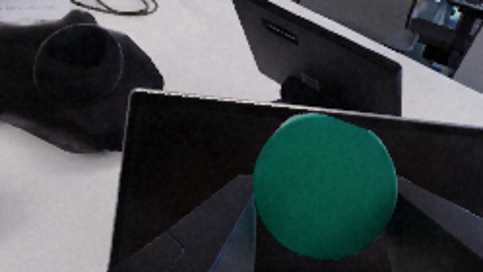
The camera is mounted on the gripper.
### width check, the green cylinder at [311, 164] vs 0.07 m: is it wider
Nope

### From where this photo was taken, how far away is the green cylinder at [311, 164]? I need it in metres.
0.091 m.

